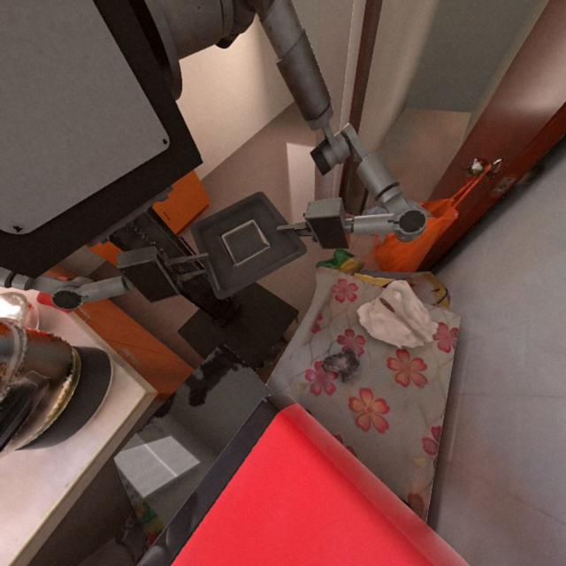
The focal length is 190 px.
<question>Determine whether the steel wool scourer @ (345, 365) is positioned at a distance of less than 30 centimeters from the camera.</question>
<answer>no</answer>
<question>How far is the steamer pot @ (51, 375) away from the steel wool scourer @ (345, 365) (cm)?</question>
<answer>67 centimeters</answer>
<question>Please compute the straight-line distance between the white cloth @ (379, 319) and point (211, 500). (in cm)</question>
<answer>48 centimeters</answer>
